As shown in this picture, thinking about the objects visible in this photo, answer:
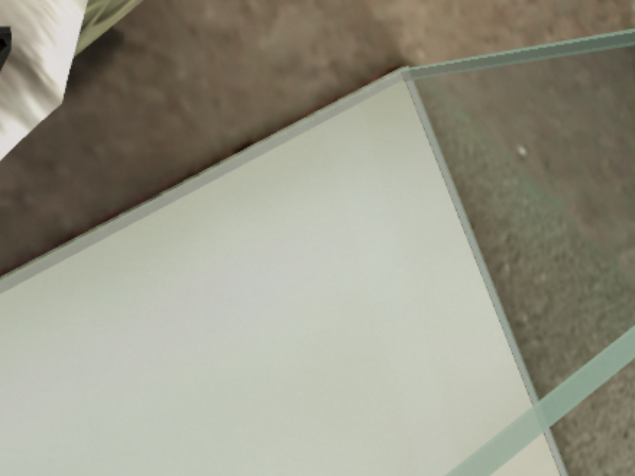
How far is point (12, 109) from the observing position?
0.215 m

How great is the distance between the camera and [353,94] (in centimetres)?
48.7

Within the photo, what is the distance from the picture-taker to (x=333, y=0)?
48.8 cm

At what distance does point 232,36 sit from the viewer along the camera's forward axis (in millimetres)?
463

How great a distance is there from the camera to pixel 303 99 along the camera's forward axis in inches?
18.96

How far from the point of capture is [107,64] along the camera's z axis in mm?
435

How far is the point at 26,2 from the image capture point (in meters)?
0.225

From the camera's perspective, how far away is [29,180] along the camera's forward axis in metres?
0.421
